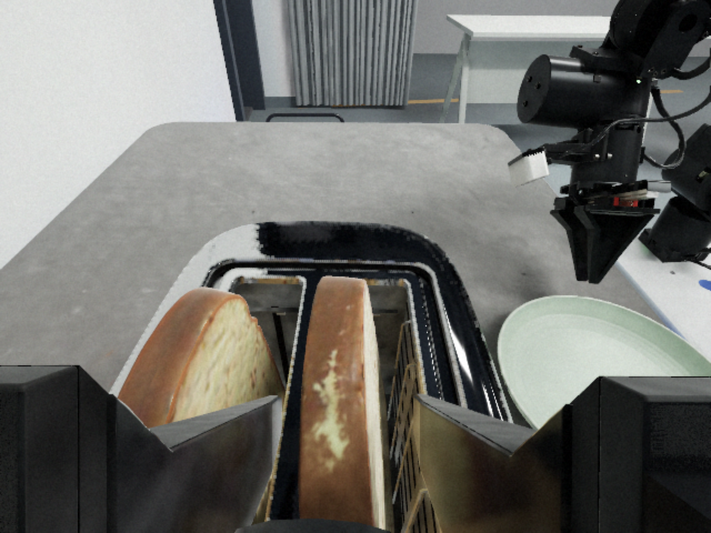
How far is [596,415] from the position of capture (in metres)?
0.039

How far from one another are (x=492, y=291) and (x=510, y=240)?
0.114 meters

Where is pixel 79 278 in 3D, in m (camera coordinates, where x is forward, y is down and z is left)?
(0.449, 0.014, 0.330)

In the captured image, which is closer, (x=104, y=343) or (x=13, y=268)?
(x=104, y=343)

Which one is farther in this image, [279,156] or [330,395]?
[279,156]

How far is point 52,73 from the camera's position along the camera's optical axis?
1.795 feet

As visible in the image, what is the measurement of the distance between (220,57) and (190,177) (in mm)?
875

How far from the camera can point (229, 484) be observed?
7.2cm

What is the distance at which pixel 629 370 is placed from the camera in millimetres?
357

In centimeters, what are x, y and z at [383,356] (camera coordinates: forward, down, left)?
(23.6, 5.7, -1.8)

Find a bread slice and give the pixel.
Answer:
(350,438)

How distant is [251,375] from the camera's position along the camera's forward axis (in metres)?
0.158

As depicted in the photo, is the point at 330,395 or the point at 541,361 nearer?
the point at 330,395

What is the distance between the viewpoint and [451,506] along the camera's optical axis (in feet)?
0.245

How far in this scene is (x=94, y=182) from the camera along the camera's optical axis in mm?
624

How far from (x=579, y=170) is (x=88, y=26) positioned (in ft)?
2.540

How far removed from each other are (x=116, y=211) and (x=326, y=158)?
0.357m

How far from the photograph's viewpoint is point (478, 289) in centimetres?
44.5
